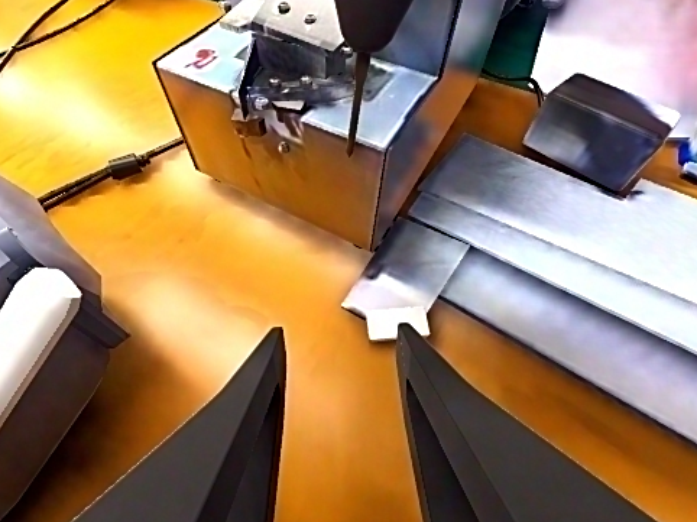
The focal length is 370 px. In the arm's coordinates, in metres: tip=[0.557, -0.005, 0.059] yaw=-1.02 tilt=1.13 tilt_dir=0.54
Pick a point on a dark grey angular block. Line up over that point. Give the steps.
Dark grey angular block: pixel (595, 113)
Spot straight below the gripper: (337, 395)
Gap right in the image ≈ 0.152 m
Gap up in the image ≈ 0.138 m
Image right, in the arm's axes = (cos(yaw), sin(yaw)) = (cos(-1.02), sin(-1.02)) = (0.523, -0.852)
Image up, in the arm's axes = (-sin(yaw), cos(yaw)) = (0.852, 0.523)
Move = gap right × image right + gap up × image up = 0.152 × (0.523, -0.852) + 0.138 × (0.852, 0.523) = (0.197, -0.057) m
New position = tip + move = (0.557, -0.005) + (0.197, -0.057) = (0.754, -0.062) m
Distance to move = √(0.197² + (-0.057)²) = 0.205 m
Lined up before moving (within 0.02 m)? 0.205 ≥ 0.02, so no
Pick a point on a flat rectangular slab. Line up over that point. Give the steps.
Flat rectangular slab: pixel (395, 278)
Spot straight below the gripper: (337, 395)
Gap right in the image ≈ 0.032 m
Gap up in the image ≈ 0.053 m
Image right, in the arm's axes = (cos(yaw), sin(yaw)) = (cos(-1.02), sin(-1.02)) = (0.523, -0.852)
Image up, in the arm's axes = (-sin(yaw), cos(yaw)) = (0.852, 0.523)
Move = gap right × image right + gap up × image up = 0.032 × (0.523, -0.852) + 0.053 × (0.852, 0.523) = (0.062, 0.000) m
New position = tip + move = (0.557, -0.005) + (0.062, 0.000) = (0.619, -0.005) m
Distance to move = √(0.062² + 0.000²) = 0.062 m
Lined up before moving (within 0.02 m)? 0.062 ≥ 0.02, so no
